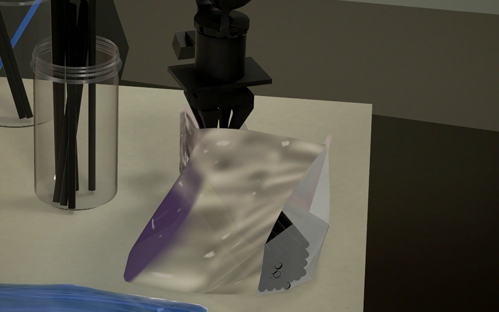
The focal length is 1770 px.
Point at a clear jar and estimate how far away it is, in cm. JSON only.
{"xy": [69, 151], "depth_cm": 198.6}
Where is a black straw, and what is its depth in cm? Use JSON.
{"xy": [92, 36], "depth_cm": 201.3}
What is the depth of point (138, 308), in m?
1.793
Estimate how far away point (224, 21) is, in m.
1.929
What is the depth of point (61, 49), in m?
2.014
